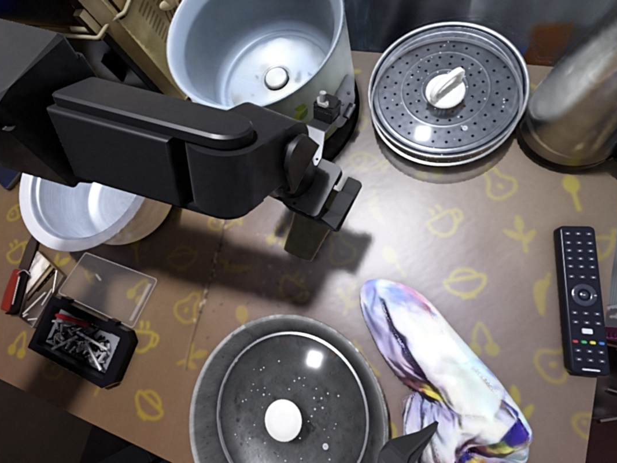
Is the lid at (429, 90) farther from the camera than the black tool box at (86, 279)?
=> No
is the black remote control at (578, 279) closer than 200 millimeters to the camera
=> No
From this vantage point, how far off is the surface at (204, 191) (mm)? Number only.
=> 262
